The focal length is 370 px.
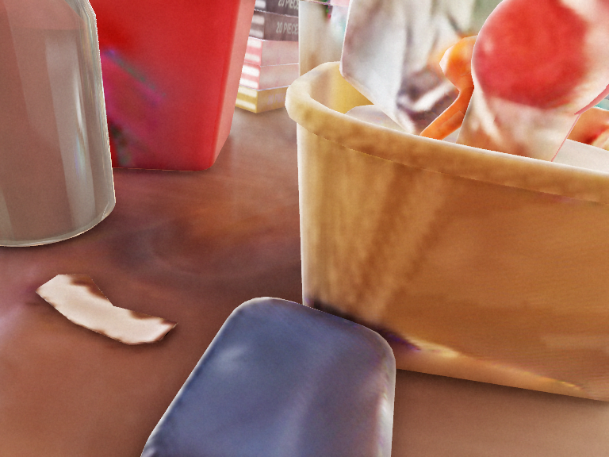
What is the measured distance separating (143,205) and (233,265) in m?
0.068

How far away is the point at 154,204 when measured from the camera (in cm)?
19.7

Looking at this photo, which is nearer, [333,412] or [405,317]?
[333,412]

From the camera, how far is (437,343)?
4.53 inches

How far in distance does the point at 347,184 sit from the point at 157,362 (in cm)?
8.4

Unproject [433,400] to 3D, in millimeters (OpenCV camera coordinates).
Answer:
(43, 57, 122)

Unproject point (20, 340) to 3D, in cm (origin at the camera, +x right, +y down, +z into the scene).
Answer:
(-8.9, 3.5, 11.4)

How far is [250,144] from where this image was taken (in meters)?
0.302

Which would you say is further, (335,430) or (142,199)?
(142,199)

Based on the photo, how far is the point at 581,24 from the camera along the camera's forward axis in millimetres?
75

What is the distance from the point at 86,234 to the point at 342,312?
125mm

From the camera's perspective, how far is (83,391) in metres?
0.104

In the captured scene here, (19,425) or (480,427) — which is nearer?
(19,425)

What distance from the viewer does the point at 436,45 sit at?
0.117m

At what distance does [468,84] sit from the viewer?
106mm

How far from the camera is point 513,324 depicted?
0.106 meters

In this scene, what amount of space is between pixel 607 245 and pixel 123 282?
0.154 metres
